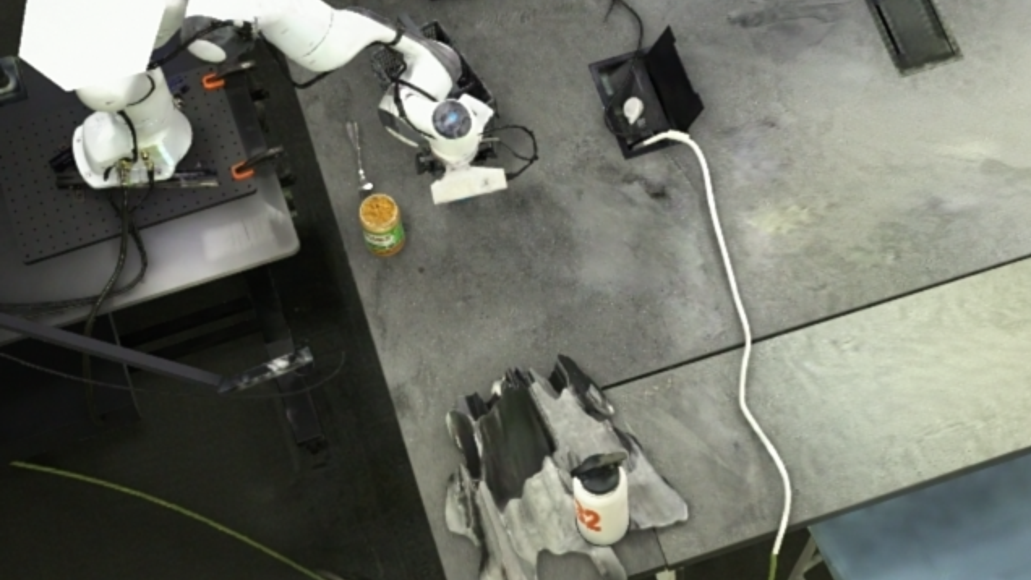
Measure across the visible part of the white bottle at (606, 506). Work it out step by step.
Actual size ≈ 9.0 cm
Edge pixels: (575, 510), (627, 504)
Size in pixels = √((627 − 575)² + (510 − 504)²) = 52 px
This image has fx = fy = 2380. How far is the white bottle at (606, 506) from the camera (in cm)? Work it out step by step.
Distance = focal length × actual size / size in pixels = 2380 × 9.0 / 52 = 411.9 cm
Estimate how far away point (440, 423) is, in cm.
431.2
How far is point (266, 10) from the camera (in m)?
3.958
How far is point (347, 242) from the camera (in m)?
4.490
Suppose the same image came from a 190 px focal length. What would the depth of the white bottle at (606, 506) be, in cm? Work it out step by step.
Distance = focal length × actual size / size in pixels = 190 × 9.0 / 52 = 32.9 cm
